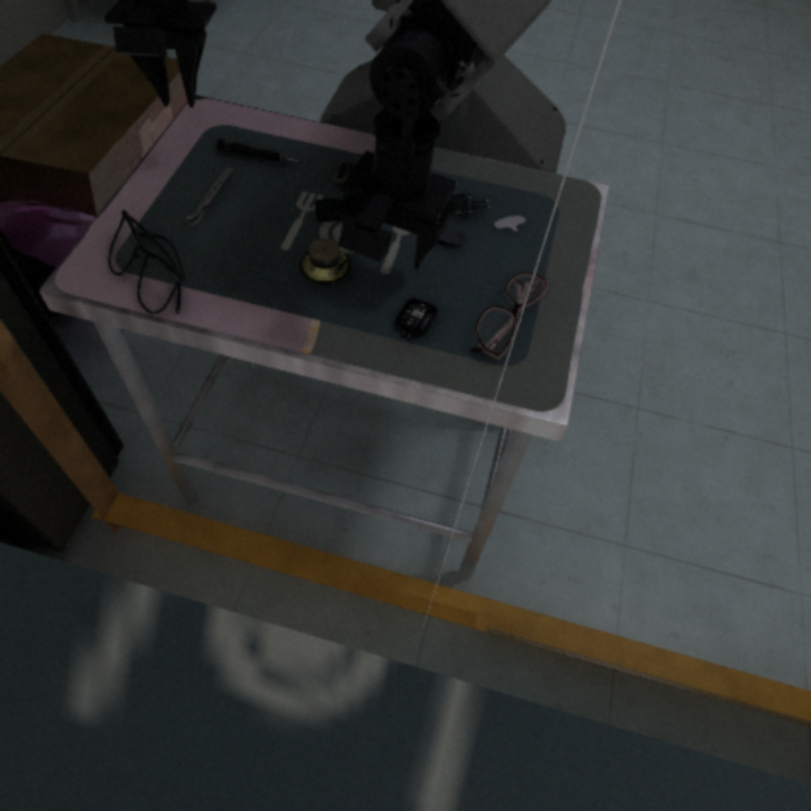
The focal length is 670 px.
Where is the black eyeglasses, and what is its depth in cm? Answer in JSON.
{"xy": [157, 290], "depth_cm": 72.2}
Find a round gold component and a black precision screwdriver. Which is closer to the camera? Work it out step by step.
Round gold component: pixel (323, 270), depth ≈ 76.2 cm
Black precision screwdriver: pixel (257, 152), depth ≈ 87.2 cm
Depths: 76.2 < 87.2
Closer: round gold component
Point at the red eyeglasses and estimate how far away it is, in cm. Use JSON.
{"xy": [488, 330], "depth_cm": 72.0}
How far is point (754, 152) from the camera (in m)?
1.939
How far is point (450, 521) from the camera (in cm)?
125.3
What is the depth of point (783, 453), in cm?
138.1
